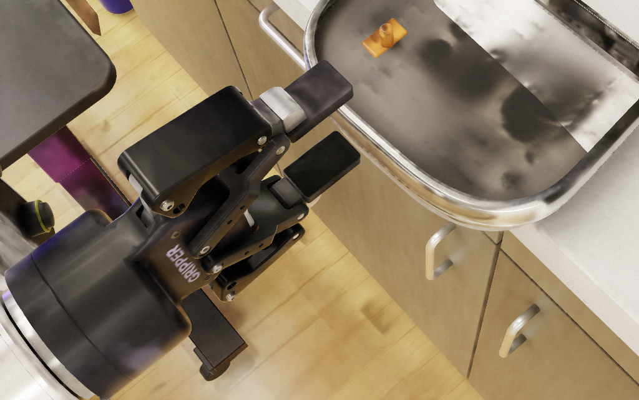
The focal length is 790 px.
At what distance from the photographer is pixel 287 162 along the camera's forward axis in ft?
3.91

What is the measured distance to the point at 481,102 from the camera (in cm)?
45.2

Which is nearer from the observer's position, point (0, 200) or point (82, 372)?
point (82, 372)

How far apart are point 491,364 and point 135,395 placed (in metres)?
0.63

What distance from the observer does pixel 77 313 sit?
32.6 cm

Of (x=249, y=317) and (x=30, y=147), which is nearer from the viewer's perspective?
(x=30, y=147)

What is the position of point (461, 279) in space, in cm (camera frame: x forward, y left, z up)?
(80.8, -14.5, -8.1)

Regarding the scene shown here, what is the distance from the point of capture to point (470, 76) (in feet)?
1.51

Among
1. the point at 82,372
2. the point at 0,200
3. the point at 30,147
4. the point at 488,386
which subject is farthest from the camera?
the point at 488,386

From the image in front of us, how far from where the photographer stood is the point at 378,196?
2.842 feet

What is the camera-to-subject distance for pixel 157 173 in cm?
30.8

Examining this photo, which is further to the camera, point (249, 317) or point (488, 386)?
point (249, 317)

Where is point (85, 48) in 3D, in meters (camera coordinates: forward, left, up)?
(0.642, 0.190, 0.123)

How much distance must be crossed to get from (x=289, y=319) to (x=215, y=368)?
0.530 ft

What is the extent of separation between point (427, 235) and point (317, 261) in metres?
0.57

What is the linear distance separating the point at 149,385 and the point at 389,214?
2.063 feet

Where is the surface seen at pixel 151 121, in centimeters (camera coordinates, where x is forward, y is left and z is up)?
(151.8, 32.3, 15.0)

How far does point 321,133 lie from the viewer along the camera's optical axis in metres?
0.89

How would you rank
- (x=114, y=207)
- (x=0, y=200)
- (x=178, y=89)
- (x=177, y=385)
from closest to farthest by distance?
(x=0, y=200), (x=114, y=207), (x=177, y=385), (x=178, y=89)

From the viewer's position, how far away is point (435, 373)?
4.127ft

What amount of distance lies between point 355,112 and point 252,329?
92.9cm

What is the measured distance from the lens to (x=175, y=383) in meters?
1.30

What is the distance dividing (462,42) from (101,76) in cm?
30.4
